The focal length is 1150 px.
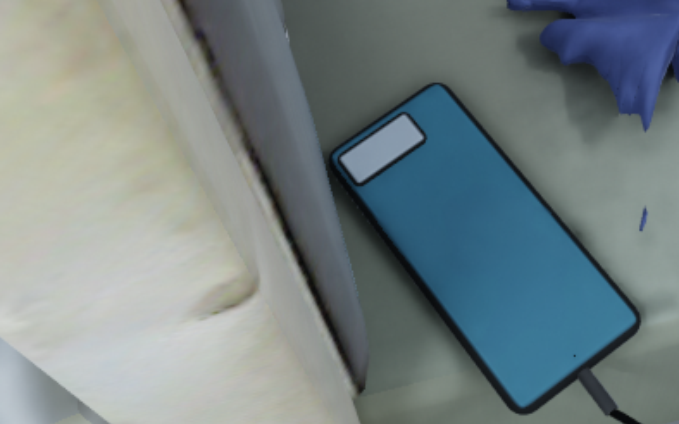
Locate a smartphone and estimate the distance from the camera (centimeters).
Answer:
[509, 274], 50.7 centimeters

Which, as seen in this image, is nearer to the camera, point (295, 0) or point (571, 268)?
point (571, 268)

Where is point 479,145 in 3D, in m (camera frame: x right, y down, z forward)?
(0.066, -0.031, 0.536)

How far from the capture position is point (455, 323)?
0.502 m

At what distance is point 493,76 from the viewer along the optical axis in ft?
1.840

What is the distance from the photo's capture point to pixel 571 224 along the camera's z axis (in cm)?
52.2

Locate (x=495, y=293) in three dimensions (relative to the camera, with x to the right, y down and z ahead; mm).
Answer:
(69, 36, 504)

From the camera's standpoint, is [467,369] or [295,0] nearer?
[467,369]

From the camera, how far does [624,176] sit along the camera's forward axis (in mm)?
528

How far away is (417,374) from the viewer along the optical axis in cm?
50.7

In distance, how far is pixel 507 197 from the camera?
0.523m

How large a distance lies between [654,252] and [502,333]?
0.080 m

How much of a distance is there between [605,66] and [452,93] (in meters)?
0.074

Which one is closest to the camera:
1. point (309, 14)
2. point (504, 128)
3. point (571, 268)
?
point (571, 268)

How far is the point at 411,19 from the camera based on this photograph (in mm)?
582

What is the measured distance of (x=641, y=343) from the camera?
1.660 feet

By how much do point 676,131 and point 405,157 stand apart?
128 millimetres

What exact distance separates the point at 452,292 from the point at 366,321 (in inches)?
1.64
